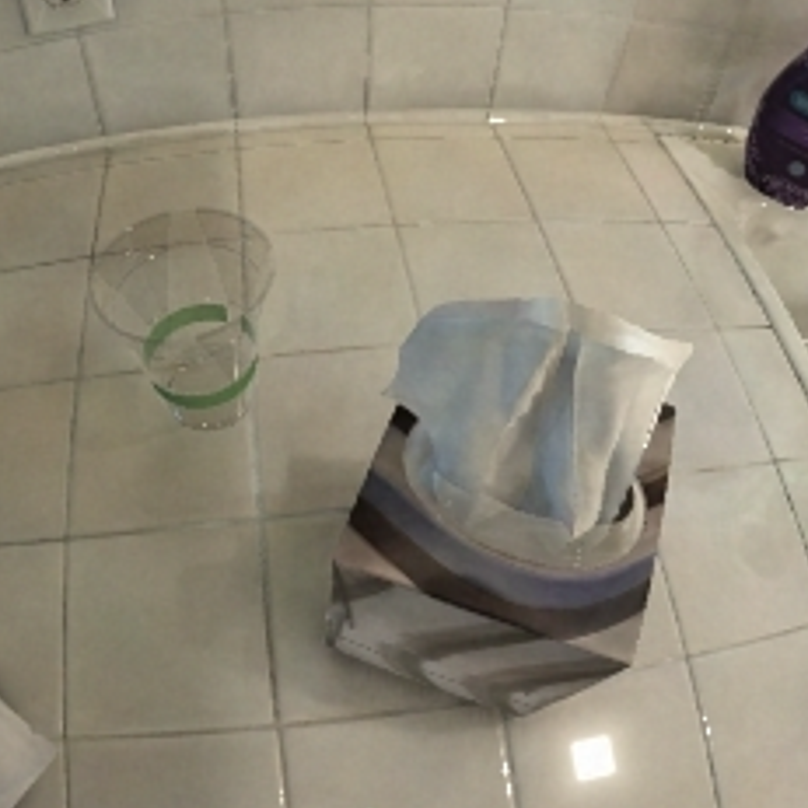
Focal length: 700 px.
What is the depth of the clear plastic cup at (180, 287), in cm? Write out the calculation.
Physical size ≈ 10.7 cm
Edge pixels: (161, 401), (194, 206)
Size in pixels = √((194 − 161)² + (401 − 206)²) = 198 px
Distance = focal length × physical size ÷ size in pixels = 700 × 10.7 ÷ 198 = 37.8 cm
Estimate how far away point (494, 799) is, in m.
0.31
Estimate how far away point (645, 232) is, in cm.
49.7
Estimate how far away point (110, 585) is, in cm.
36.4
